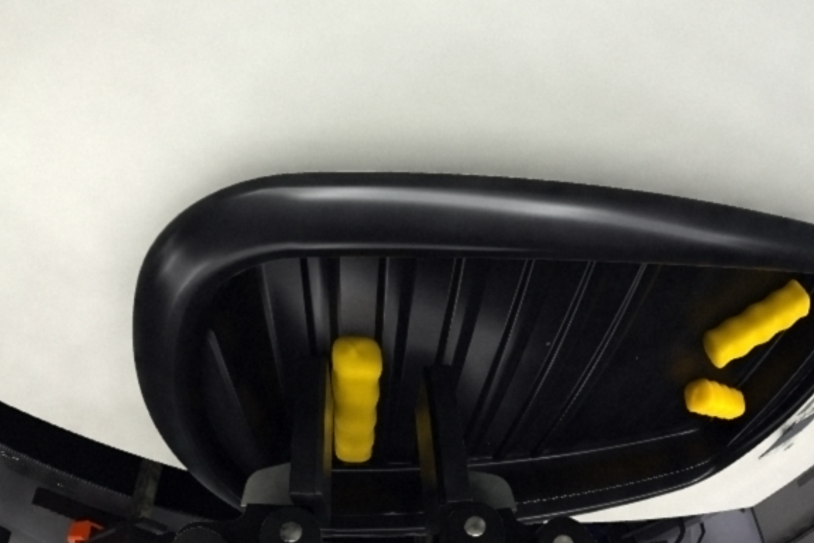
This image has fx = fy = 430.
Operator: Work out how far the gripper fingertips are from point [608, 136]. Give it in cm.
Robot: I'd put it at 8.5 cm.
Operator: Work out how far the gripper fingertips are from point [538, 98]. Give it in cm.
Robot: I'd put it at 8.2 cm.
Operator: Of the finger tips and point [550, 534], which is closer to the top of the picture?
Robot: The finger tips are nearer the top of the picture than point [550, 534].
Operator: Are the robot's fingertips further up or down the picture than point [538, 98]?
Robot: The robot's fingertips are further down in the picture.
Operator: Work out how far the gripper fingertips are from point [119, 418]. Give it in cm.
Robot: I'd put it at 10.9 cm.
